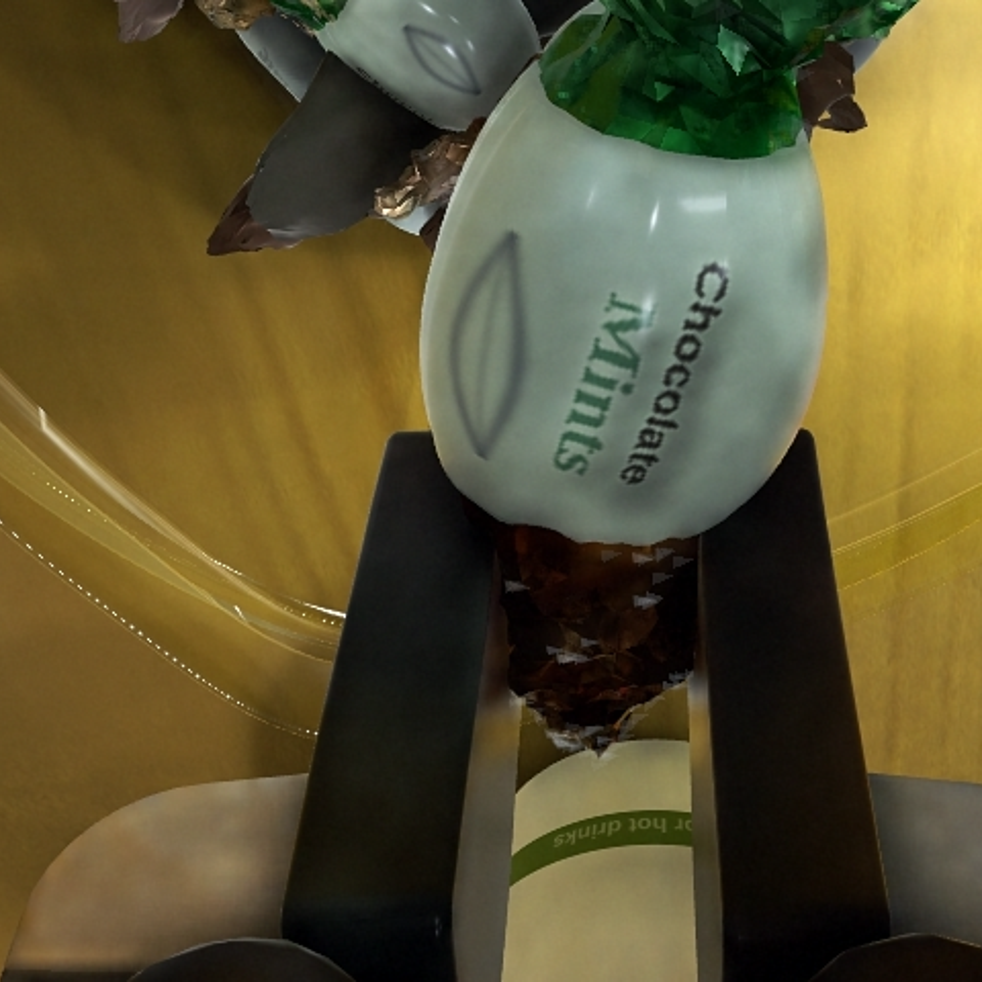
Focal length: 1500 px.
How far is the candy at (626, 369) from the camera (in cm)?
7.2
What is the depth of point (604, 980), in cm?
21.7
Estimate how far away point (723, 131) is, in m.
0.065
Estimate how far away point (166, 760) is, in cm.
26.7
